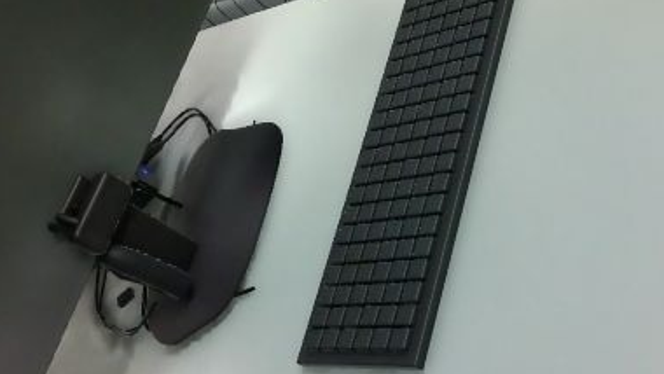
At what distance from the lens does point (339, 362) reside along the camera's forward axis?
742 mm

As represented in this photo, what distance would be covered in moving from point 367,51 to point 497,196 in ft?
0.927

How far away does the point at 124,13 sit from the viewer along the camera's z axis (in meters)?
0.940

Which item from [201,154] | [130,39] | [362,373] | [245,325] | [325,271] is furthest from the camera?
[201,154]

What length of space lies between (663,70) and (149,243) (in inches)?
19.98

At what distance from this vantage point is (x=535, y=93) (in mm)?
748

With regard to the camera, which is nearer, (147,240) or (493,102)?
(493,102)

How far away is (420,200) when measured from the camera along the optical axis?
758 millimetres

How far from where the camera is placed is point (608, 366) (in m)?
0.581

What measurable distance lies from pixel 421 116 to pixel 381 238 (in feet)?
0.380

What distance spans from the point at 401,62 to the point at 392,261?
210 millimetres

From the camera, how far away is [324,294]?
2.579ft

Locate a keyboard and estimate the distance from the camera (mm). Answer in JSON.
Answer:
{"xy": [387, 191], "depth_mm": 793}

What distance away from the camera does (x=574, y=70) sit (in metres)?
0.730

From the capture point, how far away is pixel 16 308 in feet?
2.729

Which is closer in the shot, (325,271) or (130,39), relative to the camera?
(325,271)

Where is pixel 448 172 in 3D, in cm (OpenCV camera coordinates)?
(9.4, -1.2, 75.5)

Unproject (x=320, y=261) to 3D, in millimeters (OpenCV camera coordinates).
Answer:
(-10, 66, 840)
